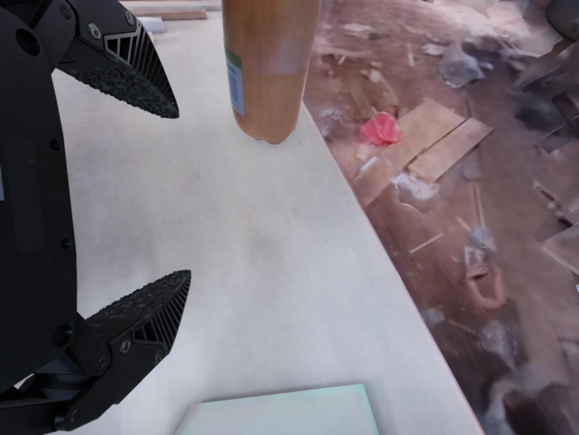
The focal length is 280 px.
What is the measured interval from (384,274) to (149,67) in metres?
0.25

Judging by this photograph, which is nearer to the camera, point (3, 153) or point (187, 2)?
point (3, 153)

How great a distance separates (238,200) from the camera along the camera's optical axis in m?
0.30

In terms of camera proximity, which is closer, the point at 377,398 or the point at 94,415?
the point at 94,415

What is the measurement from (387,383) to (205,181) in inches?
10.33

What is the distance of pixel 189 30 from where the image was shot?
497mm

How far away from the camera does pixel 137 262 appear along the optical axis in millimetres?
254

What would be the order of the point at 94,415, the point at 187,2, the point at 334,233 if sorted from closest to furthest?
the point at 94,415
the point at 334,233
the point at 187,2

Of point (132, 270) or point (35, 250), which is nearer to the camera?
point (35, 250)

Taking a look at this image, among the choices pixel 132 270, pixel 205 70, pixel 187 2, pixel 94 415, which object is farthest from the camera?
pixel 187 2

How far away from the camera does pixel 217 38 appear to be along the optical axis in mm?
490

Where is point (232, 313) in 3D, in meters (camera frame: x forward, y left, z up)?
(0.238, 0.049, -0.082)

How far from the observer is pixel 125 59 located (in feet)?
0.38

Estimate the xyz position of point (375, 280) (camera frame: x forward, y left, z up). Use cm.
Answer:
(26.7, -8.3, -6.1)

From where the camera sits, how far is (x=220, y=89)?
16.12 inches

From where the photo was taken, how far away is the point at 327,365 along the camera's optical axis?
222 mm

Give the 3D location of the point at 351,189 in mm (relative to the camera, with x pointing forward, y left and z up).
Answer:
(327, -74, 33)

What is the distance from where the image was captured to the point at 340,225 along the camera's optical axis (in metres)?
0.30

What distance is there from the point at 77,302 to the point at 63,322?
20.7 cm

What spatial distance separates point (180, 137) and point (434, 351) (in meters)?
0.36

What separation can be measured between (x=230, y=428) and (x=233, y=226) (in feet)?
0.55

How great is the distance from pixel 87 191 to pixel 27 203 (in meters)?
0.28

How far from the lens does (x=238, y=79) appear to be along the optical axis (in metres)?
0.28
